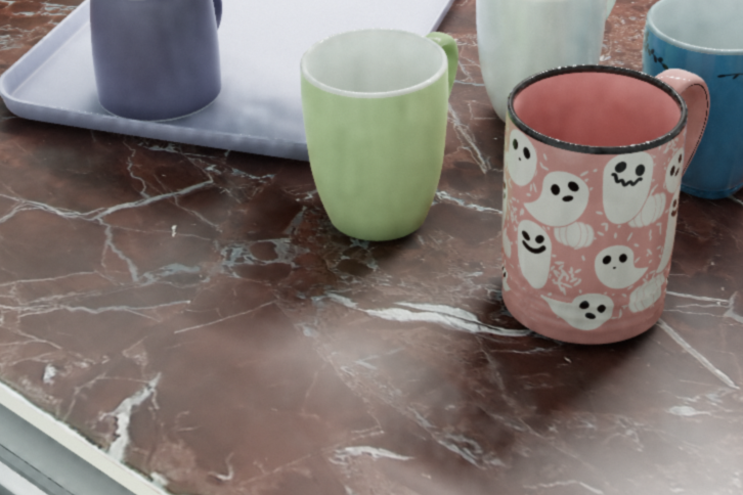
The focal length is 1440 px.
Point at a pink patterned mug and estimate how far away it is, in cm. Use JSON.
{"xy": [609, 241], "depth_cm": 70.0}
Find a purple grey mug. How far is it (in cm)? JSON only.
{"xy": [162, 56], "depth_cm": 93.9}
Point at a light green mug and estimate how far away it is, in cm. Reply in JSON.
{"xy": [374, 83], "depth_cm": 85.1}
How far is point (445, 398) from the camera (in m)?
0.71
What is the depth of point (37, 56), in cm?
104.0
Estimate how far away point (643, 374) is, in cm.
71.5
